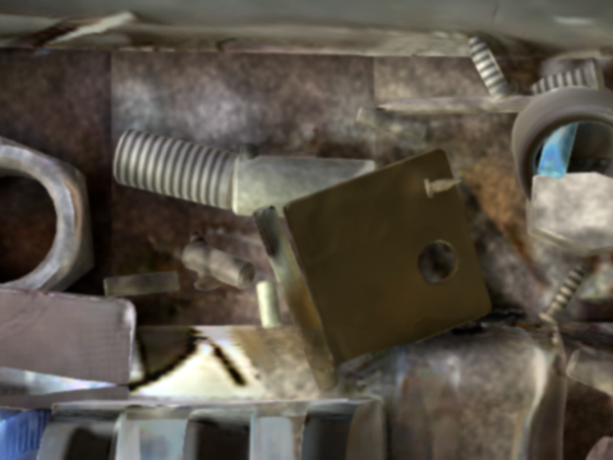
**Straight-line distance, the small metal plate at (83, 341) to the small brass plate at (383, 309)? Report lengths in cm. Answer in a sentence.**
The distance from the small metal plate at (83, 341) to the small brass plate at (383, 309) is 6.4 cm.

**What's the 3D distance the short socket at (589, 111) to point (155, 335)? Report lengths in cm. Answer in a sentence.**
Going straight from the short socket at (589, 111) to point (155, 335) covers 10.5 cm.

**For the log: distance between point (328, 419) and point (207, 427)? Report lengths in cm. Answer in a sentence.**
The segment joining point (328, 419) and point (207, 427) has a length of 2.1 cm.

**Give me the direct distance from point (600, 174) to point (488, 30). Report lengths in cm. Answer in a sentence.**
The vector from point (600, 174) to point (488, 30) has a length of 4.1 cm.

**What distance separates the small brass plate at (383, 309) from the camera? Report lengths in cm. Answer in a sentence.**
From the viewpoint of this photo, the small brass plate at (383, 309) is 29.1 cm away.

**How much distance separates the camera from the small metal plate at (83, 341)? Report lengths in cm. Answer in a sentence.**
The range from the camera to the small metal plate at (83, 341) is 29.2 cm.

